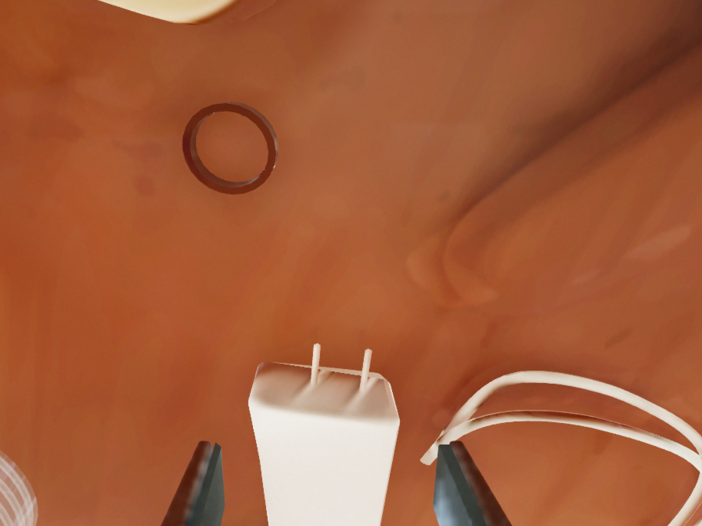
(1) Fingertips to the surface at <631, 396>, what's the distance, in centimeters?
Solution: 9.0
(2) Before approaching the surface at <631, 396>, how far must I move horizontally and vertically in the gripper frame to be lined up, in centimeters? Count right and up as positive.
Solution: 8.8, 2.0
